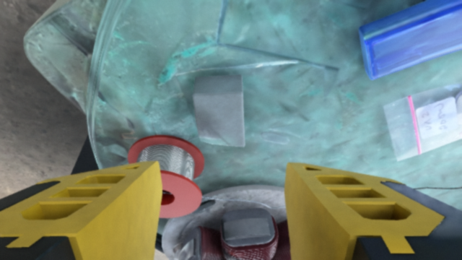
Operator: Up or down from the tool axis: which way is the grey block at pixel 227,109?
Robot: Up
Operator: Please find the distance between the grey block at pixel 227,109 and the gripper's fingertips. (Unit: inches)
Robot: ~1.5 inches
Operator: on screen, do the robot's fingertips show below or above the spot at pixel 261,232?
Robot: Above
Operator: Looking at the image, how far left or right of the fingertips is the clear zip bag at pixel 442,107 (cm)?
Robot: 11.0 centimetres to the right
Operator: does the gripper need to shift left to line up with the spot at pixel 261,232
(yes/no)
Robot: No
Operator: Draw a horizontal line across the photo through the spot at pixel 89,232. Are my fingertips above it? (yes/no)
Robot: Yes
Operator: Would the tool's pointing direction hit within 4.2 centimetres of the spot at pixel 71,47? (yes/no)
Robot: No
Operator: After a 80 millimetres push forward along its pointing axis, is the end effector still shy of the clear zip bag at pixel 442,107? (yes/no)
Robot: No
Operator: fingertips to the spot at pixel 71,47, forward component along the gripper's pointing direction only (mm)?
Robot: ~65 millimetres
